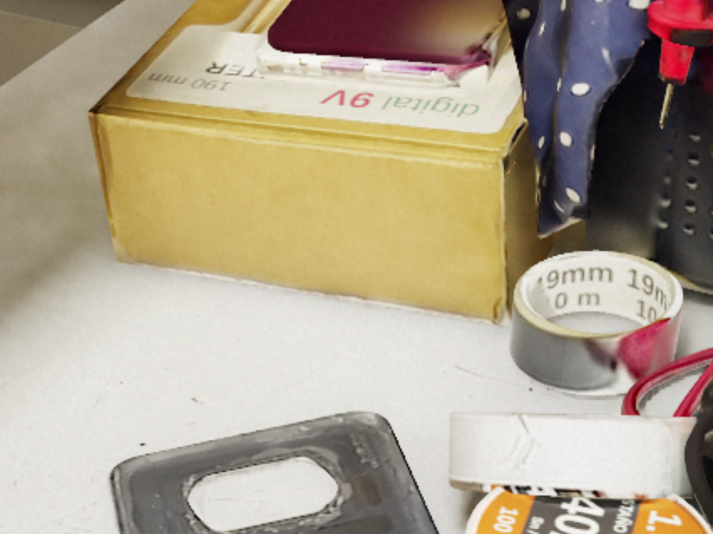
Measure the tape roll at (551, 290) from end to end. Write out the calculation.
Physical size: about 4.5 cm
Edges: (512, 315), (679, 330)
Size in the image = sqrt((679 - 512)^2 + (330 - 315)^2) = 168 px
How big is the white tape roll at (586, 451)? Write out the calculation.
Physical size: about 5.5 cm
Edges: (448, 452), (684, 458)
Size in the image = sqrt((684 - 448)^2 + (458 - 452)^2) = 236 px
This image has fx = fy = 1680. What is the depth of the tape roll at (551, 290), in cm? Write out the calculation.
Depth = focal length * physical size / size in the image = 1680 * 4.5 / 168 = 45.0 cm
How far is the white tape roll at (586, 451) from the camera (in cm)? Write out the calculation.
Depth = focal length * physical size / size in the image = 1680 * 5.5 / 236 = 39.2 cm
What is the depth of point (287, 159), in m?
0.492
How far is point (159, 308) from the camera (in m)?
0.523
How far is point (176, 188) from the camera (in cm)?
51.7
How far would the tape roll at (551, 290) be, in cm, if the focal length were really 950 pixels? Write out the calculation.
Depth = focal length * physical size / size in the image = 950 * 4.5 / 168 = 25.4 cm
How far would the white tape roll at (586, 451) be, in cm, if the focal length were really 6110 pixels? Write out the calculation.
Depth = focal length * physical size / size in the image = 6110 * 5.5 / 236 = 142.4 cm
